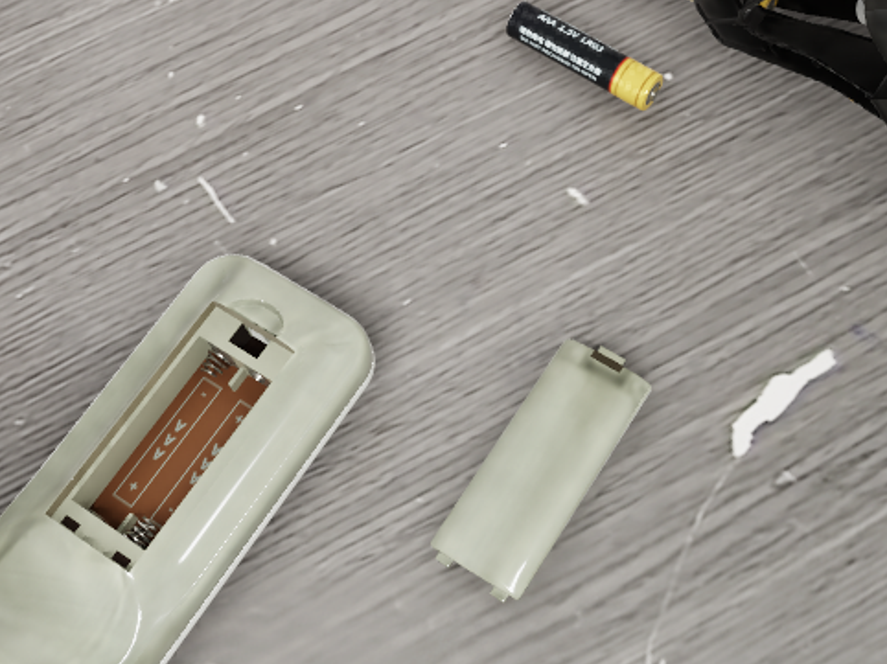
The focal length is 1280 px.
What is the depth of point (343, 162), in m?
0.333
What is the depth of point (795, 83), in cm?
33.4
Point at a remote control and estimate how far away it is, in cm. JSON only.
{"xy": [116, 561], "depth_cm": 27.6}
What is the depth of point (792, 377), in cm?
30.3
